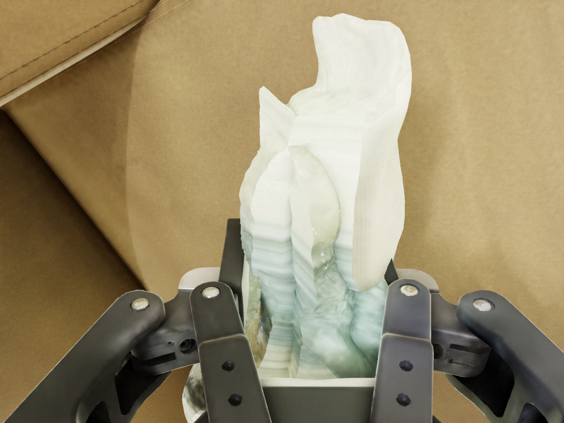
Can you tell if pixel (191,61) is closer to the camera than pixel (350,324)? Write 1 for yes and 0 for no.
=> 0
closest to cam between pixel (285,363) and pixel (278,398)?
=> pixel (278,398)
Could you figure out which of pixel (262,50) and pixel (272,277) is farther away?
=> pixel (262,50)
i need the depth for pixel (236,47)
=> 8.9 inches
